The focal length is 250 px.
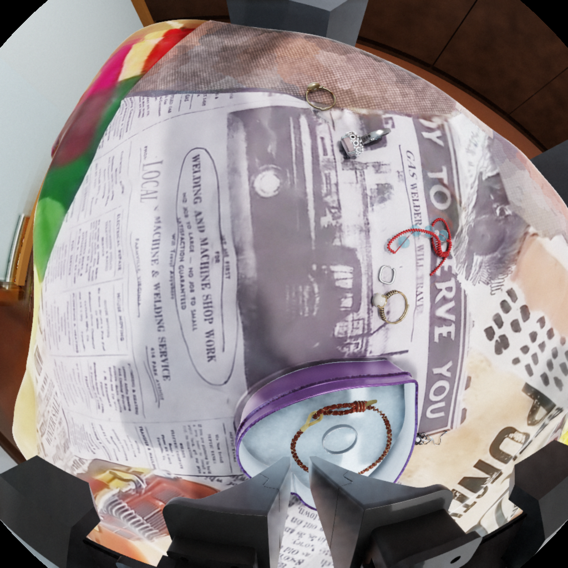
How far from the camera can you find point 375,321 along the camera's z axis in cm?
14.0

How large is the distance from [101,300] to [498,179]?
0.282m

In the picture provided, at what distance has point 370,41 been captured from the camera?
2.426 feet

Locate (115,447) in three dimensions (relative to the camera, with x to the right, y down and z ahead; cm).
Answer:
(-13.0, 12.5, 13.7)

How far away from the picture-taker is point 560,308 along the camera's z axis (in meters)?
0.106

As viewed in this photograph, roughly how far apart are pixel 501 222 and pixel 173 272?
0.215 m

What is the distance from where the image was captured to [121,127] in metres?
0.132

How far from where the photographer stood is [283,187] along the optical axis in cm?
12.8

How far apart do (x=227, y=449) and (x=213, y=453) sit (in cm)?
1.0

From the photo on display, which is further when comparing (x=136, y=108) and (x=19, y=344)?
(x=19, y=344)

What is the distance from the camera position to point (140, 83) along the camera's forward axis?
0.130 metres

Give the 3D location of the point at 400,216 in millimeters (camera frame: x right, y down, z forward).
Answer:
(68, -39, 134)

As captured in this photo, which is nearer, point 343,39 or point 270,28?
point 270,28

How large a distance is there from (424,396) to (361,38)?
1369 mm

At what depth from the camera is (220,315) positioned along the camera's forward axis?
14.0 centimetres

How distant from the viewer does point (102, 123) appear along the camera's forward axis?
13.8cm
